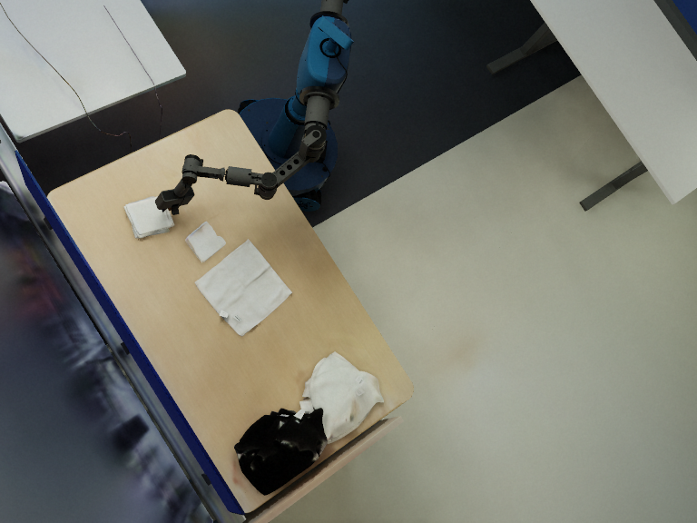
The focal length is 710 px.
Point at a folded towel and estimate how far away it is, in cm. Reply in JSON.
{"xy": [208, 238], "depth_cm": 305.1}
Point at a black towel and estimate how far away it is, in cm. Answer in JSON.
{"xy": [294, 438], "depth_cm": 278.6}
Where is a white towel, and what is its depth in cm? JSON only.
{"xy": [246, 280], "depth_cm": 304.9}
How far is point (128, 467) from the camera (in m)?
2.668
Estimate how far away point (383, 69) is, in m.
4.390
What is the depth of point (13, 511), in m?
2.523
